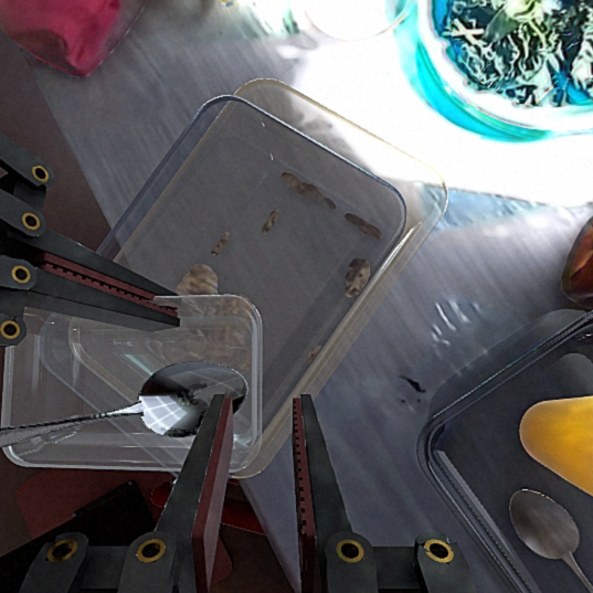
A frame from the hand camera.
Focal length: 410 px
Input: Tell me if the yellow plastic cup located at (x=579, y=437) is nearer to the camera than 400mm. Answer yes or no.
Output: Yes.
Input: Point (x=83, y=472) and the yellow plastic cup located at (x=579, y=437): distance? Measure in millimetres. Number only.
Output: 1173
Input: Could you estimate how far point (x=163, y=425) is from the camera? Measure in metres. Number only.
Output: 0.209
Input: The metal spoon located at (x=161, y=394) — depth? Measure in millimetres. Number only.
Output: 216
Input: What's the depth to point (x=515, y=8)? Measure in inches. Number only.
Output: 15.1
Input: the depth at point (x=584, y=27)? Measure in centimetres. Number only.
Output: 38.1
